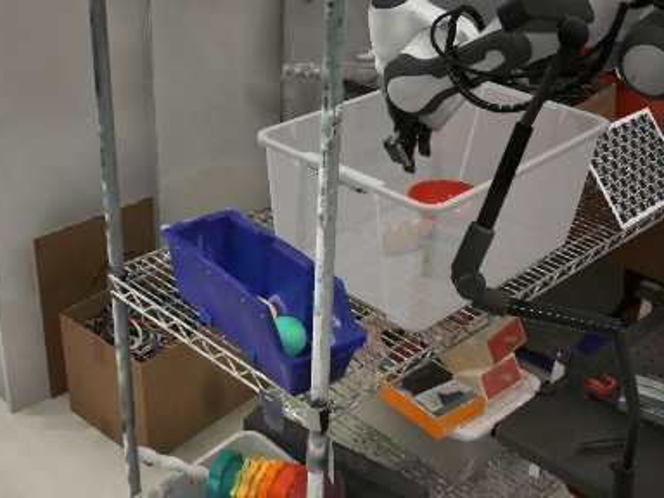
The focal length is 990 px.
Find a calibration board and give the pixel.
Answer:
(637,154)

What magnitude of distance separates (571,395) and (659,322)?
0.273 metres

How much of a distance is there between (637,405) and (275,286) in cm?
65.3

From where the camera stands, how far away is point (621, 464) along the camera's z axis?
1201mm

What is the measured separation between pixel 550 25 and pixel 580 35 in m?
0.034

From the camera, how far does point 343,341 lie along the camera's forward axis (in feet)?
4.673

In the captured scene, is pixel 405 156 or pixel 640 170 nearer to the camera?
pixel 405 156

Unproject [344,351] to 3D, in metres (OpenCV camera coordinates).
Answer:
(0.019, 0.148, 1.426)

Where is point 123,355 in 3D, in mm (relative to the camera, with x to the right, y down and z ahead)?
(-375, 192, 1777)

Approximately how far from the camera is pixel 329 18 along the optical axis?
3.736ft

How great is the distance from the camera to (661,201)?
2.063 meters

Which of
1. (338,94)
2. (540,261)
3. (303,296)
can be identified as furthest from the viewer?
(540,261)

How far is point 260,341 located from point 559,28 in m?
0.646

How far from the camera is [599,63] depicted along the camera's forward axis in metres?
1.211

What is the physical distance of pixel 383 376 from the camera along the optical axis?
4.876 feet

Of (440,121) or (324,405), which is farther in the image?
(440,121)

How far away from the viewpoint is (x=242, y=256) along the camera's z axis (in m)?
1.661

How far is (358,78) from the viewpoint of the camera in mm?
2481
